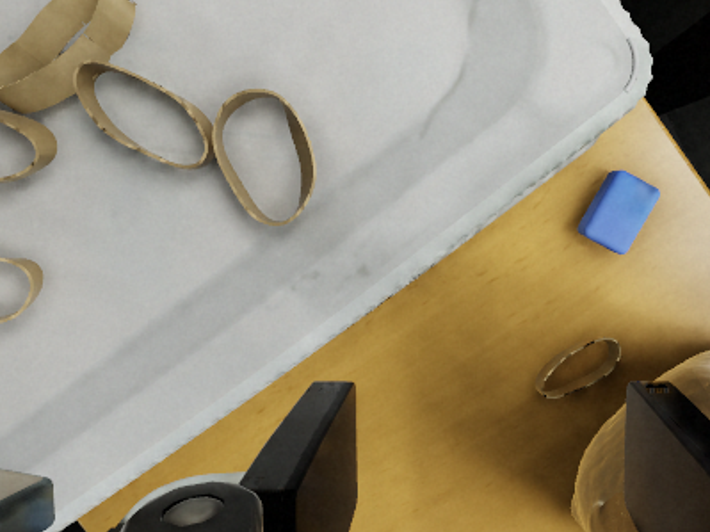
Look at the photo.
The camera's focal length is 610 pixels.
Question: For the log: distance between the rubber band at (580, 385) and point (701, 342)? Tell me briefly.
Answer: They're about 80 mm apart.

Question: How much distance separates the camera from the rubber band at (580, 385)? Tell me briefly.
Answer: I'd estimate 357 mm.

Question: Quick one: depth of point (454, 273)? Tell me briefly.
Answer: 375 mm or so.

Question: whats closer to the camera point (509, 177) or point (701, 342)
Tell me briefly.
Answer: Looks like point (509, 177).

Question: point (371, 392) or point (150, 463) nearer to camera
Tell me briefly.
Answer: Looks like point (150, 463).

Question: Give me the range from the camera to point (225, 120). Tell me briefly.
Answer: 229 mm from the camera.

